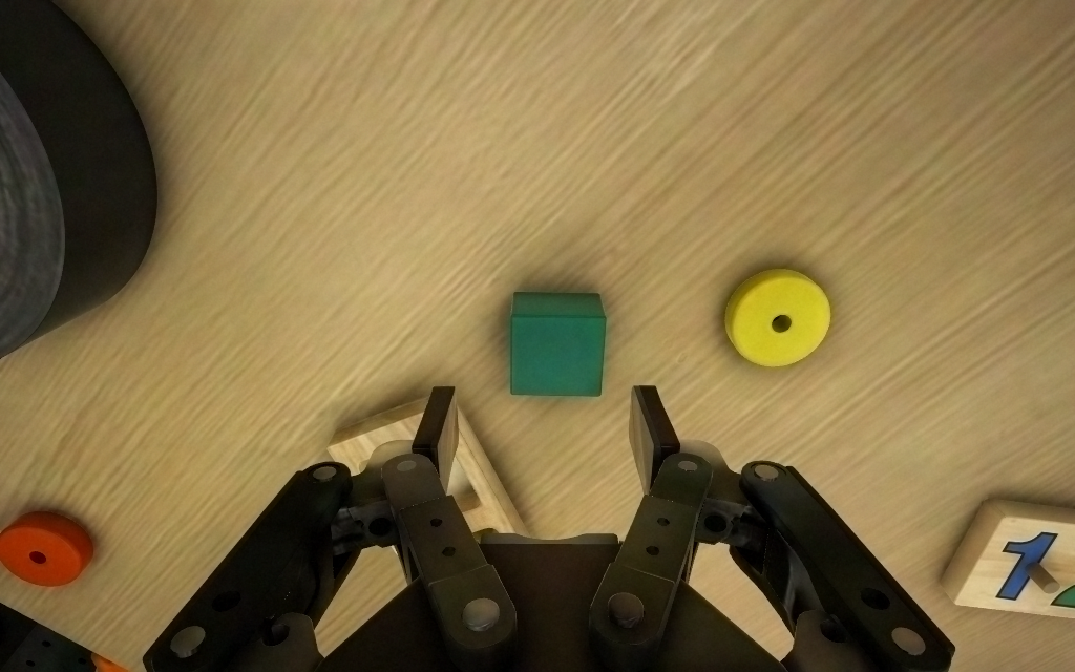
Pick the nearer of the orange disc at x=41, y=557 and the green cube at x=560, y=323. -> the green cube
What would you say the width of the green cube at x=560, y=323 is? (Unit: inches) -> 1.3in
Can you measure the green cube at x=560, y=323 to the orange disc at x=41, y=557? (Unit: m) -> 0.265m
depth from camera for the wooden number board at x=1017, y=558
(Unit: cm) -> 27.3cm
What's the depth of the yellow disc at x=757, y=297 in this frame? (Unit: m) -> 0.226m
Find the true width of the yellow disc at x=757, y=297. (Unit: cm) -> 3.7cm
